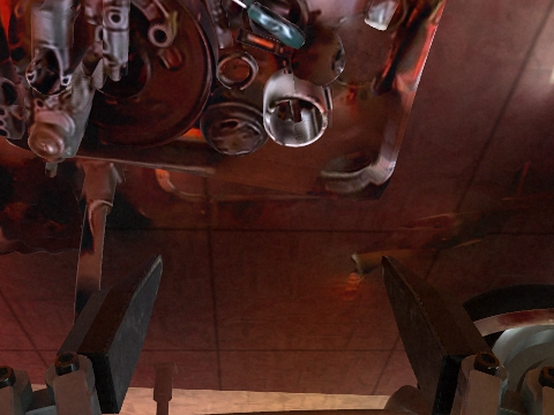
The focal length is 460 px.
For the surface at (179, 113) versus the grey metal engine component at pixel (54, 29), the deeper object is the surface at (179, 113).
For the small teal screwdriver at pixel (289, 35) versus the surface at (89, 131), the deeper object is the surface at (89, 131).
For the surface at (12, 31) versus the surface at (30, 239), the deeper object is the surface at (30, 239).
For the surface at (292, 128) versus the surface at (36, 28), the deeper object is the surface at (292, 128).
